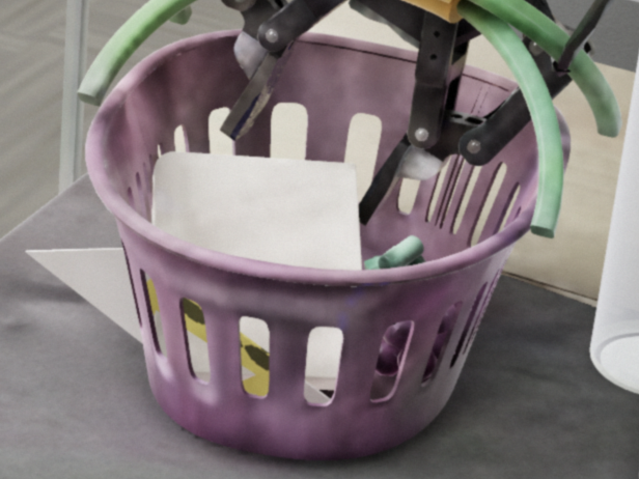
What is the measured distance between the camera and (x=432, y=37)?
84.7 cm

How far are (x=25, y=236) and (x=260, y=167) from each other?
0.116 metres

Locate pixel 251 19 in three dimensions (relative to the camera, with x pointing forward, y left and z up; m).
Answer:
(0.874, 0.025, 0.082)

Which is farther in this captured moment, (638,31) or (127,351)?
(638,31)

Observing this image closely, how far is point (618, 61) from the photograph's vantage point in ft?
3.756

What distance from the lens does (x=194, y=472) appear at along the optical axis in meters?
0.800

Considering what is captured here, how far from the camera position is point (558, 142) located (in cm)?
78.3

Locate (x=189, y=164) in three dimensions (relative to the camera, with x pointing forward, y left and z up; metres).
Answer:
(0.868, 0.048, 0.028)

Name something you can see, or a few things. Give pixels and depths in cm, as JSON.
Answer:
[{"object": "purple basket", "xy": [191, 71], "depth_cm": 90.2}]

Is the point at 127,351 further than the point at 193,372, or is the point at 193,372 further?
the point at 127,351

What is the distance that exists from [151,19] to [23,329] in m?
0.131

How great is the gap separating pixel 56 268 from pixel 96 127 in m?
0.063

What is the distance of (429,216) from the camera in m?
0.978

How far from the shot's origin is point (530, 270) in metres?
0.945

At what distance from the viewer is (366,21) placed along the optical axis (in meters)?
1.154

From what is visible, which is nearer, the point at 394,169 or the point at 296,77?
the point at 394,169

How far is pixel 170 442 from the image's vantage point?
815mm

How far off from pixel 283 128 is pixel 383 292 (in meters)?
0.292
